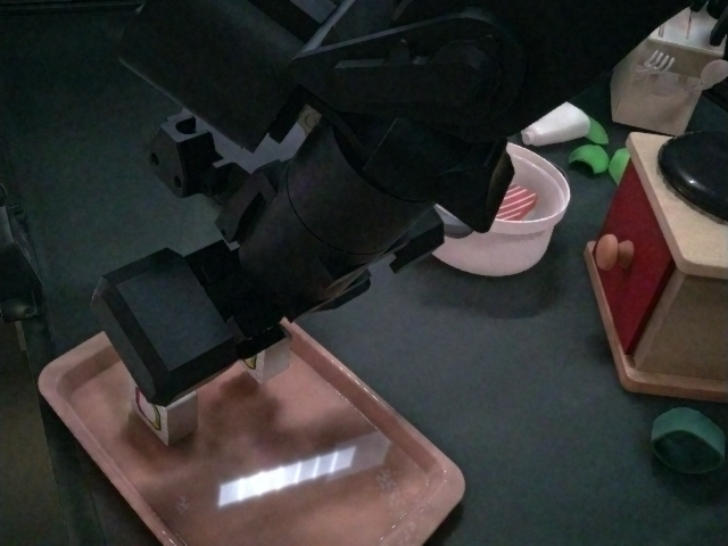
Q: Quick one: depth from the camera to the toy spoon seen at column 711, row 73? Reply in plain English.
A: The photo places the toy spoon seen at column 711, row 73 at a depth of 71.3 centimetres.
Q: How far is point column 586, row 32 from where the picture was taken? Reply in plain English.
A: Along the camera's viewing axis, point column 586, row 32 is 23.1 centimetres out.
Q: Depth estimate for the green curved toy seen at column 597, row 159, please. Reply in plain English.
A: The estimated depth of the green curved toy seen at column 597, row 159 from the camera is 72.0 centimetres.
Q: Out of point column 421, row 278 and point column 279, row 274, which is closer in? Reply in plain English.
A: The nearer to the camera, of point column 421, row 278 and point column 279, row 274, is point column 279, row 274.
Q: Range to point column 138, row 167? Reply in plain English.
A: The photo places point column 138, row 167 at a depth of 63.4 centimetres.
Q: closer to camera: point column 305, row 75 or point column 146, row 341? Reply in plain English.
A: Between point column 305, row 75 and point column 146, row 341, the one more in the foreground is point column 305, row 75.
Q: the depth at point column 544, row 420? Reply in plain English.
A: The z-distance from the camera to point column 544, row 420 is 48.6 centimetres.
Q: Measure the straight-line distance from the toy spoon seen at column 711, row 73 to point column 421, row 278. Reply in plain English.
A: Point column 421, row 278 lies at a distance from the toy spoon seen at column 711, row 73 of about 35.9 centimetres.
